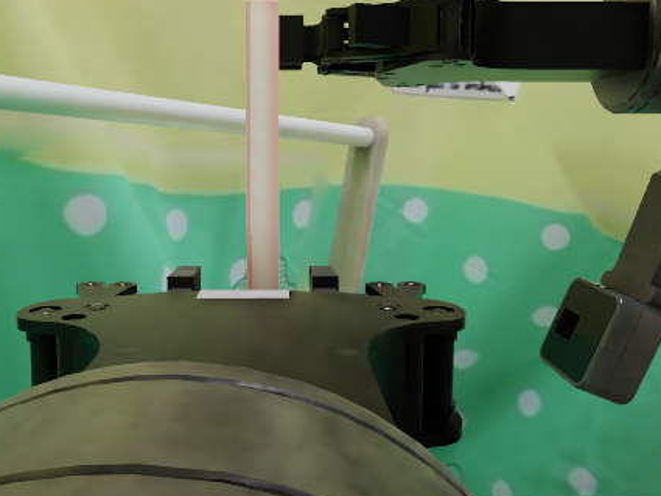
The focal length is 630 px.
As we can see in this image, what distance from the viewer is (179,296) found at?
139 mm

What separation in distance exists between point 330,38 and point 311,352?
0.160 m

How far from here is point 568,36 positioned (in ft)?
0.799

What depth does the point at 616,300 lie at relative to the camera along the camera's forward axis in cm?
26.4

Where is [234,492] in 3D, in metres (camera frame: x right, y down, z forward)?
(-0.005, 0.011, 0.029)

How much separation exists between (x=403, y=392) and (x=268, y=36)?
0.123 metres

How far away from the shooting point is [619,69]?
24.7 centimetres

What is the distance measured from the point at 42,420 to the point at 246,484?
0.014m

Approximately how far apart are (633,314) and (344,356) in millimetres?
199

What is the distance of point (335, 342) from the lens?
107mm

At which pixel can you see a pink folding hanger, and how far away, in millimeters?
[266, 269], 203 millimeters

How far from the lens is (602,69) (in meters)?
0.246

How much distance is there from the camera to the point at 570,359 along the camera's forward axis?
28.0 centimetres

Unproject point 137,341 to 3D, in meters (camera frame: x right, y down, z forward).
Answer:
(-0.033, 0.016, 0.105)

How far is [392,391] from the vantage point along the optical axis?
119 millimetres
